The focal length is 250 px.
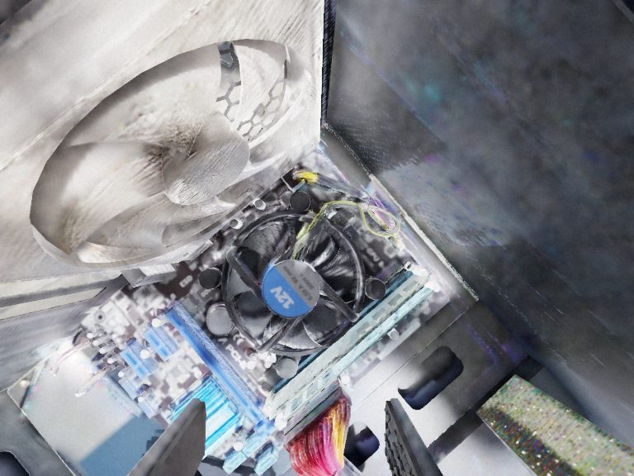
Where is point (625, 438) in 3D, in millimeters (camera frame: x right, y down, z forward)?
(206, 134, 168)

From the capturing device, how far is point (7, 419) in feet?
0.606

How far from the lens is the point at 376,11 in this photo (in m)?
0.094

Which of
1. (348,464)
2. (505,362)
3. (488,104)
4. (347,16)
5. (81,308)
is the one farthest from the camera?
(505,362)

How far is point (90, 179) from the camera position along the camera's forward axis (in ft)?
0.246

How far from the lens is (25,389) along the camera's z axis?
0.192 metres

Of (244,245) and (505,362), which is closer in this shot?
(244,245)

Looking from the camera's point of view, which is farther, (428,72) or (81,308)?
(81,308)

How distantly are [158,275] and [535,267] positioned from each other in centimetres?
21.9

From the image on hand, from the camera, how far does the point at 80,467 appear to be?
19.1cm

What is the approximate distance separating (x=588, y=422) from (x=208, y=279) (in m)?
0.230

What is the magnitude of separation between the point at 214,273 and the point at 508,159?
160 mm

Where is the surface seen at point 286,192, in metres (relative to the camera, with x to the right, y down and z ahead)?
(-0.023, -0.036, 0.196)

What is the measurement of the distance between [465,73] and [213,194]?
0.368 feet

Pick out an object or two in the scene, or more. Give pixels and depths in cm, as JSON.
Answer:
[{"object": "main power plug", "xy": [331, 440], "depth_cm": 14.5}, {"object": "thin looped cable", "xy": [378, 221], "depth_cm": 16.9}]

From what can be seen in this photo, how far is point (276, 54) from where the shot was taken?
9.2 cm

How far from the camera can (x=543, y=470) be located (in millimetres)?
135

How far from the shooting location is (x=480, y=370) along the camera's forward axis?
199 mm
